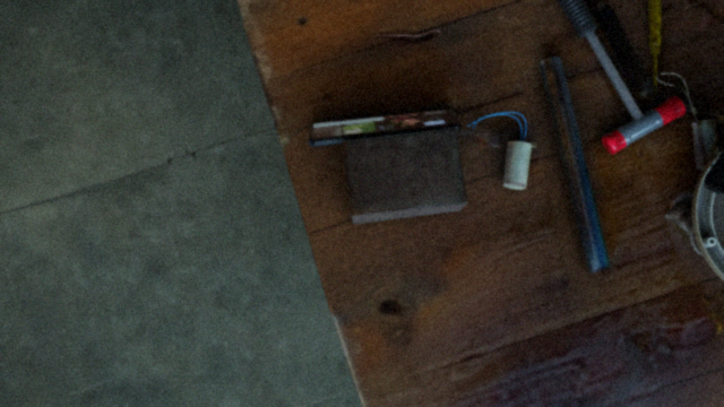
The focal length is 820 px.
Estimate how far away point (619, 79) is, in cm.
96.2
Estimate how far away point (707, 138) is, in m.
0.944
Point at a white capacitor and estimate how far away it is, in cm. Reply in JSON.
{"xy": [513, 167], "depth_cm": 94.3}
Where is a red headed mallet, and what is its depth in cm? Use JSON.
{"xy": [586, 24], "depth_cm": 96.6}
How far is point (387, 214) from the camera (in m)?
0.904
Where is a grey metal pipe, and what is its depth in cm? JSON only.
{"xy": [559, 98], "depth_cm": 95.2}
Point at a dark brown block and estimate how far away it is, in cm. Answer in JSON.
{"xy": [408, 181], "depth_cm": 88.7}
